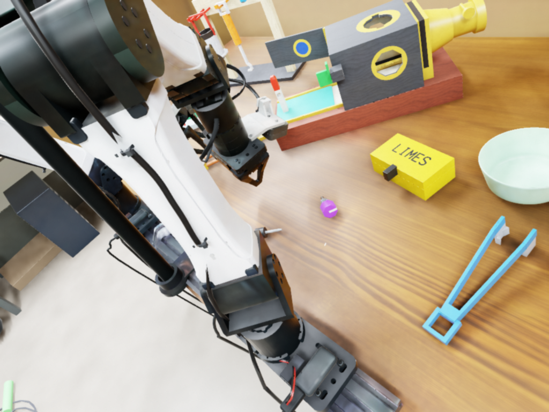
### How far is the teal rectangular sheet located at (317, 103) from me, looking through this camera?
About 30.2 in.

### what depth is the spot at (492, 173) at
About 21.3 in.

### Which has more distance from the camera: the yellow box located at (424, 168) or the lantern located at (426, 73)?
The lantern.

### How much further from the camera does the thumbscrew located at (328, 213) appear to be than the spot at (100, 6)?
About 15.6 in.

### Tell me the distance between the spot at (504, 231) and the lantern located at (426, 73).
About 13.9 in.

